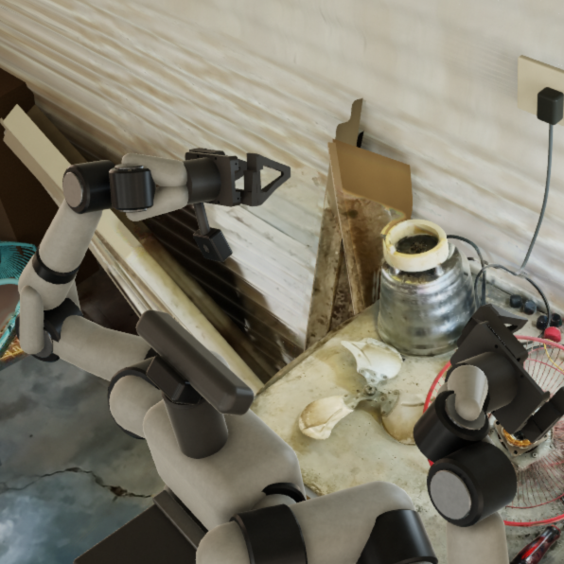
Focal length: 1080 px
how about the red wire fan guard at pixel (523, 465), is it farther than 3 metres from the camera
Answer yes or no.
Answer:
no
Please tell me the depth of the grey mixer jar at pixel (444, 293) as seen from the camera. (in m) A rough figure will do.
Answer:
I'd estimate 1.8 metres.
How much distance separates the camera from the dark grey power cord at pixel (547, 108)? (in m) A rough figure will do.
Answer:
That's 1.6 metres.
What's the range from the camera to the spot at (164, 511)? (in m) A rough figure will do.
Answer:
Around 1.3 metres.
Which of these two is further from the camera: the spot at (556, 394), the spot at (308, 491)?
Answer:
Farther: the spot at (308, 491)
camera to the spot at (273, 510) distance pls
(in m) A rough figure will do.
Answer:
Depth: 1.2 metres.
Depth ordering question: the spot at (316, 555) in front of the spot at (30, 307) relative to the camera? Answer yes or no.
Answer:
yes
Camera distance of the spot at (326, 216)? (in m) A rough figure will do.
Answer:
Approximately 2.1 metres.
